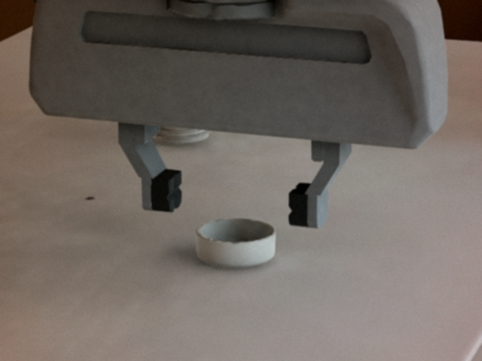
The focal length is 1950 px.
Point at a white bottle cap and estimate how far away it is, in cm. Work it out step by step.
Pixel: (240, 250)
Edges: (196, 242), (274, 242)
Span in pixels = 274 - 196 = 78 px
Actual span ≈ 3.8 cm
Depth = focal length × actual span / span in pixels = 1950 × 3.8 / 78 = 95.0 cm
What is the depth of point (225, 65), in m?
0.906
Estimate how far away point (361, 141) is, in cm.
89.4
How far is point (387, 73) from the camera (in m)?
0.879
